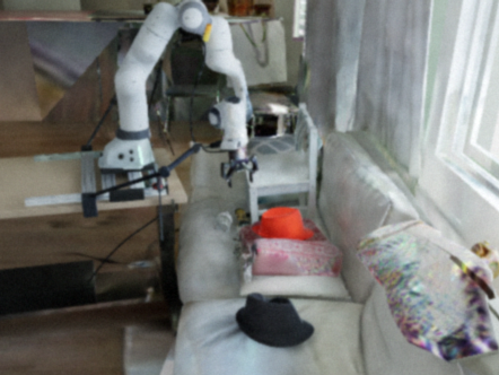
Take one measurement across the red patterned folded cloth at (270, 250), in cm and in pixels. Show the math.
Physical size: about 41.4 cm
Opposite edges: (233, 253), (335, 246)
Size in pixels = sqrt((335 - 233)^2 + (253 - 246)^2) = 102 px
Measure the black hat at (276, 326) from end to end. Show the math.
Physical size: about 22.7 cm
Opposite edges: (247, 297), (295, 345)
Size in pixels = sqrt((295 - 247)^2 + (345 - 297)^2) = 68 px
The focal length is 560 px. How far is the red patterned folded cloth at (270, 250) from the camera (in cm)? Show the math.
Distance from the camera = focal length * physical size / size in pixels = 560 * 41.4 / 102 = 227.3 cm
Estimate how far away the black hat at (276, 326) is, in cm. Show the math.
Distance from the camera = focal length * physical size / size in pixels = 560 * 22.7 / 68 = 186.9 cm
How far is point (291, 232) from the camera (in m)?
2.232
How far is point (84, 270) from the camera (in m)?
2.549
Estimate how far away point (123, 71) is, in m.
2.021
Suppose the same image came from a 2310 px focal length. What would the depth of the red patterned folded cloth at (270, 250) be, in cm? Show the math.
Distance from the camera = focal length * physical size / size in pixels = 2310 * 41.4 / 102 = 937.6 cm
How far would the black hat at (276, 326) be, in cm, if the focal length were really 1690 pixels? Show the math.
Distance from the camera = focal length * physical size / size in pixels = 1690 * 22.7 / 68 = 564.2 cm
